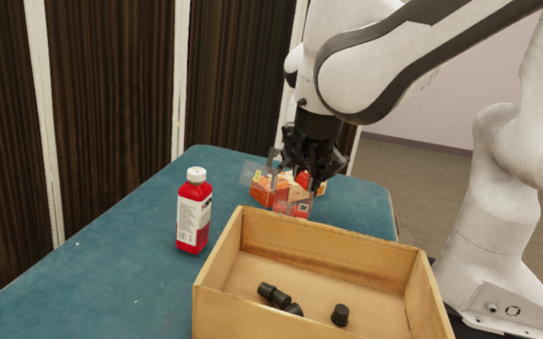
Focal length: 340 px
The camera depth at the red juice bottle at (x=198, y=220) is 699 mm.
The camera sees the spot at pixel (x=216, y=22) at a depth of 1349 mm.
Along the camera's viewing axis, the spot at pixel (x=255, y=257) is 762 mm out.
